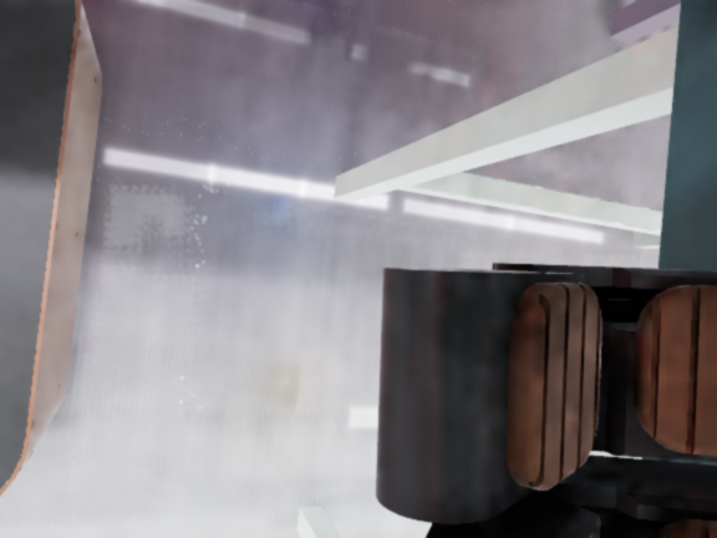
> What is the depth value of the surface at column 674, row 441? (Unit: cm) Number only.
5.9
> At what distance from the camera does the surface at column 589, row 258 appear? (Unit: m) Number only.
0.966
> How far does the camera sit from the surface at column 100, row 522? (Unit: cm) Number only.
73.8
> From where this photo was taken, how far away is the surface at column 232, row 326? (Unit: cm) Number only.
78.3
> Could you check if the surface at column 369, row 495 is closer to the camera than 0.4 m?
nope
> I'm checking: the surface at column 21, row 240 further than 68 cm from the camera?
nope
